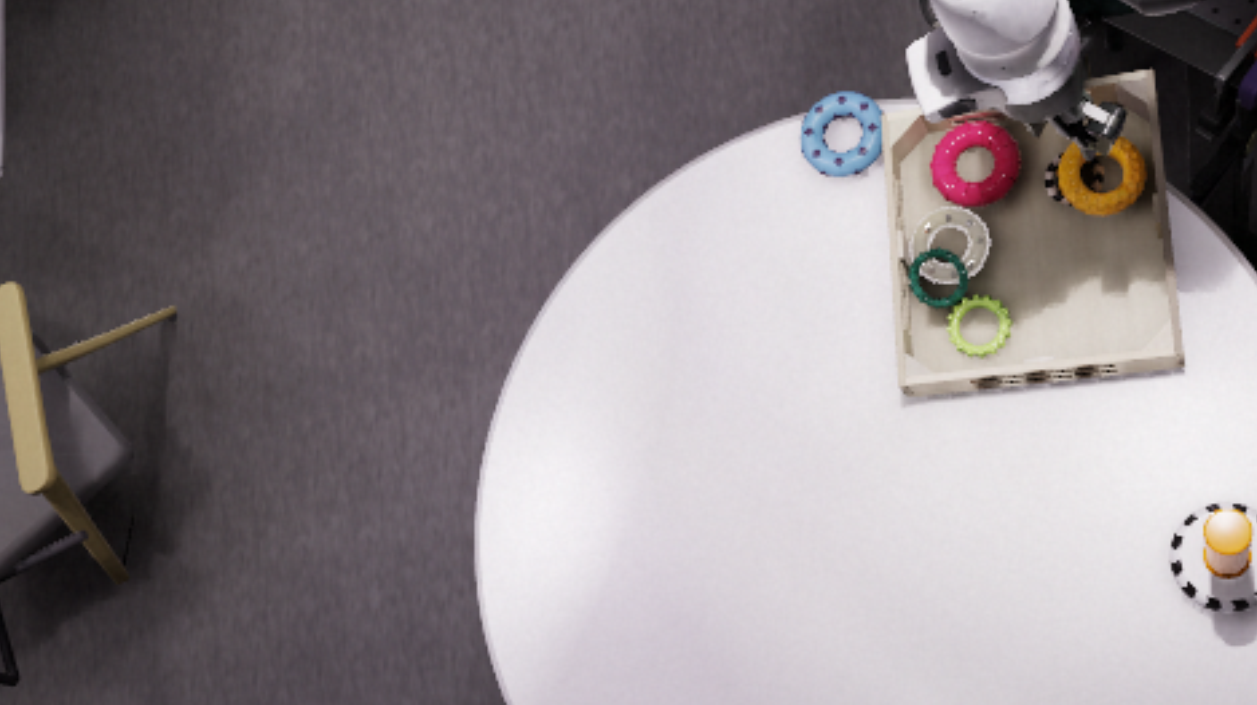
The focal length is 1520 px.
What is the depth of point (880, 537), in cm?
157.8
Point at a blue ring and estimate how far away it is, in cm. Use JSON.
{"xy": [858, 154], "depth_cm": 163.9}
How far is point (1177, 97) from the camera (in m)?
2.661
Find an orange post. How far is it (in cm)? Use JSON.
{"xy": [1223, 566], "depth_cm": 138.1}
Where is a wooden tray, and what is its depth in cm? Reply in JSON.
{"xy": [1124, 277], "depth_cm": 154.9}
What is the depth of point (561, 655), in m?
1.661
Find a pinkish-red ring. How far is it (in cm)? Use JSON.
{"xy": [942, 162], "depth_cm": 160.5}
